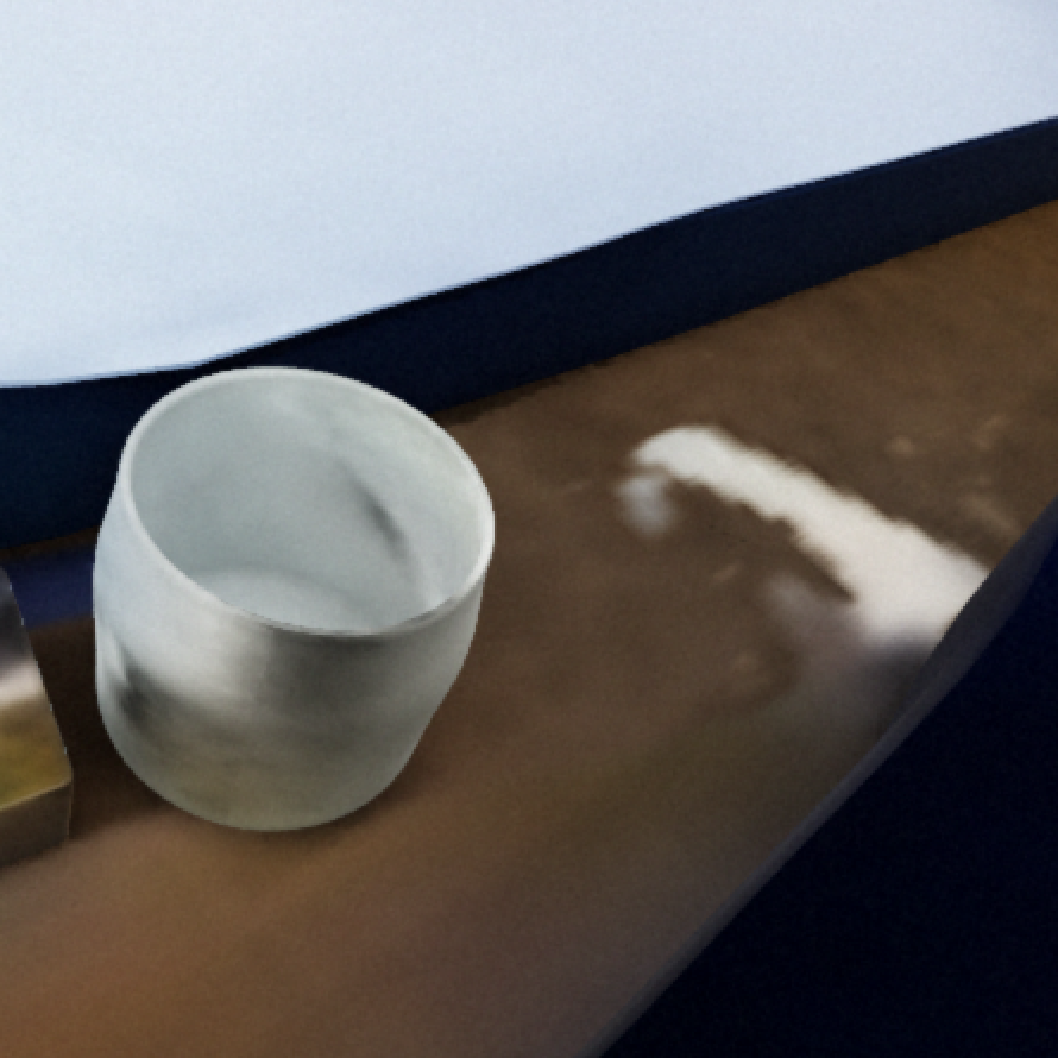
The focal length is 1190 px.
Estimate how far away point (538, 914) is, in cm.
25.0
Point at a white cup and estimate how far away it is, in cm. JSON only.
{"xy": [269, 514], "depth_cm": 27.7}
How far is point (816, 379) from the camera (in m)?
0.434
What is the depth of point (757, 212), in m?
0.400
